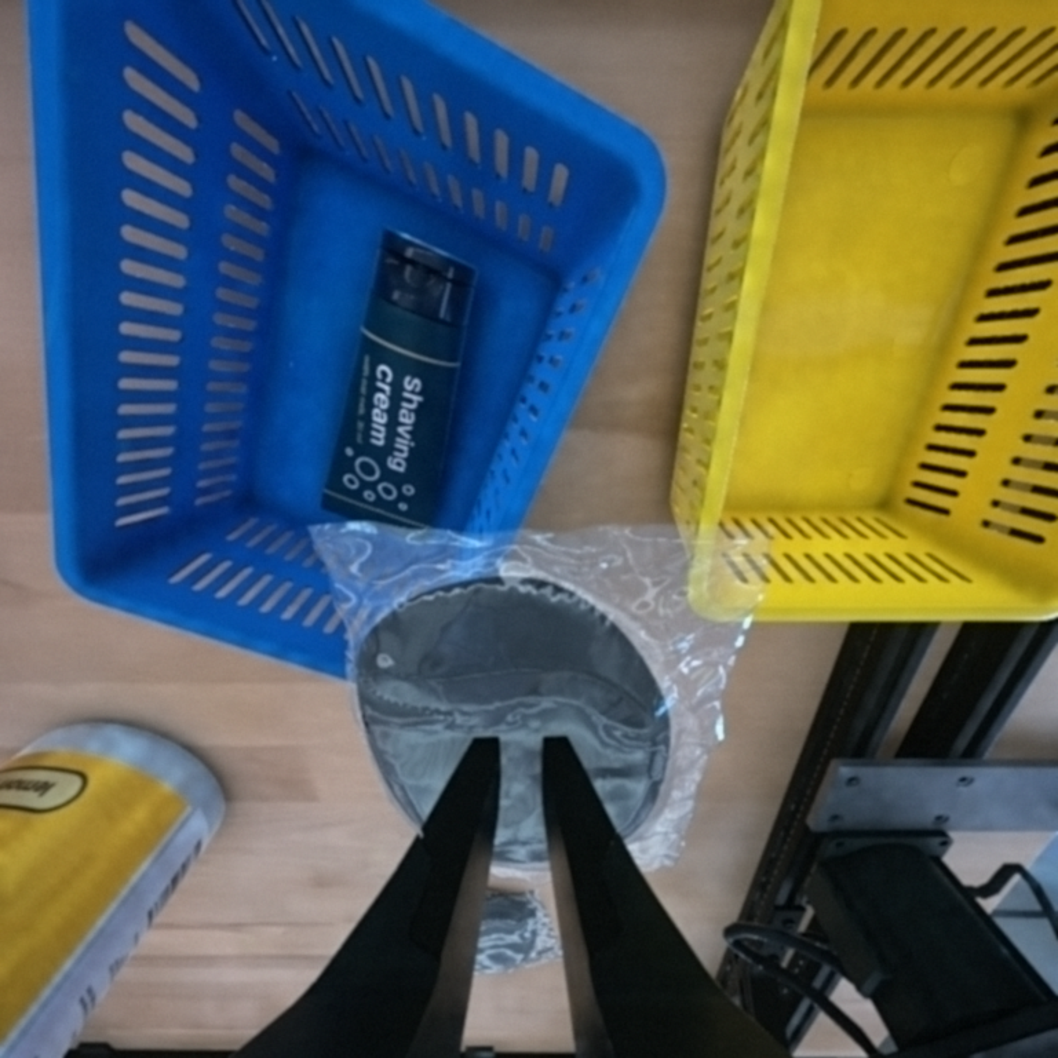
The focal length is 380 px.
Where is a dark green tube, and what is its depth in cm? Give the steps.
Position in the image: (368, 451)
Endpoints: (344, 400), (450, 421)
Span in the image = √((450 − 344)² + (421 − 400)²) = 108 px
True span ≈ 3.6 cm
Distance = focal length × true span ÷ span in the image = 380 × 3.6 ÷ 108 = 12.7 cm
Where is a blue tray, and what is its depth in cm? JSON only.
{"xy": [303, 303], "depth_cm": 13.2}
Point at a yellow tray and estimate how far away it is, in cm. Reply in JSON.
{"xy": [818, 412], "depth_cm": 14.5}
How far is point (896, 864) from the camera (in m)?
0.19
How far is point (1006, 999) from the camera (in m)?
0.15
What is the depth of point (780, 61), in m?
0.07
